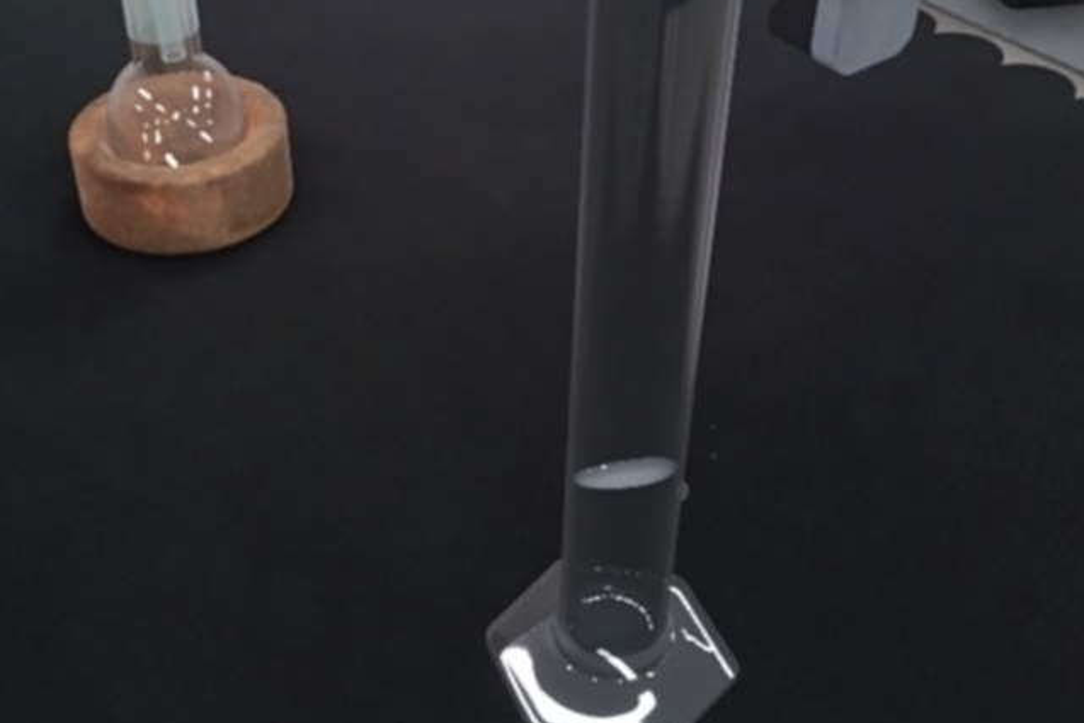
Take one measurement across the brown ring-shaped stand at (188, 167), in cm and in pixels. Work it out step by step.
Physical span ≈ 7.5 cm
Edge pixels: (76, 180), (288, 156)
Span in pixels = √((288 - 76)² + (180 - 156)²) = 213 px
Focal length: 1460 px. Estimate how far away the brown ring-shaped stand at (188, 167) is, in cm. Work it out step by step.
Depth = focal length · physical span / span in pixels = 1460 · 7.5 / 213 = 51.4 cm
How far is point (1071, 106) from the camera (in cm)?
57.8
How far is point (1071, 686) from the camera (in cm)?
36.4
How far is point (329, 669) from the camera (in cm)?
37.6
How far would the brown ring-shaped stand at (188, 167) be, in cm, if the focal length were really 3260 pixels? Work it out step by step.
Depth = focal length · physical span / span in pixels = 3260 · 7.5 / 213 = 114.8 cm
